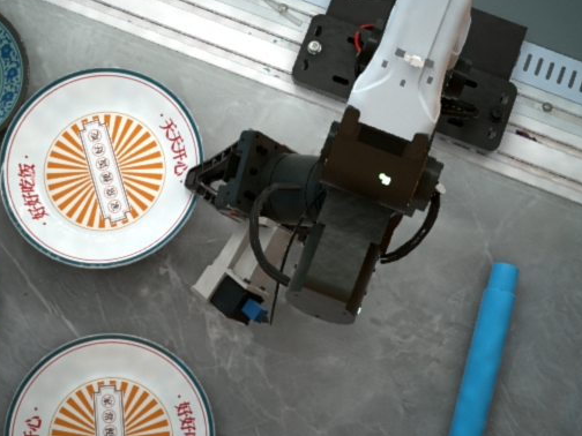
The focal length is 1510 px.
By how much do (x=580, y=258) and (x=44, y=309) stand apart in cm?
47.8

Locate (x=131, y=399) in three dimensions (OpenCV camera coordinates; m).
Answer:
(-0.137, 0.156, 1.300)

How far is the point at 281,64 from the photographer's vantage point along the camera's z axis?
4.553ft

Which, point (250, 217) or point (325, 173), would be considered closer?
point (325, 173)

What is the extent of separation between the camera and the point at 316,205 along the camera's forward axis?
3.839 ft

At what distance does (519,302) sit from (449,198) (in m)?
0.11

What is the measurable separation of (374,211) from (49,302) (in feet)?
1.13

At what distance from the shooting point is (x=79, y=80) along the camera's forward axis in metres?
1.31

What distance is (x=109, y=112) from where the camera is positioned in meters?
1.31

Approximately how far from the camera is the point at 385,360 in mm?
1327

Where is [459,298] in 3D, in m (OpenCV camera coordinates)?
(0.149, 0.071, 1.344)

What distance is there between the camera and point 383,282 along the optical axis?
1.34 m

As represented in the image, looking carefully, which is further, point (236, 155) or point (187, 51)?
point (187, 51)

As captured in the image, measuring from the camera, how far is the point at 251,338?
1.32 metres

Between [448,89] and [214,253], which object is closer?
[448,89]

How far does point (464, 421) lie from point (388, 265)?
0.510 ft

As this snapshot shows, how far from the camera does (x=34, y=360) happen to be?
131.0 cm
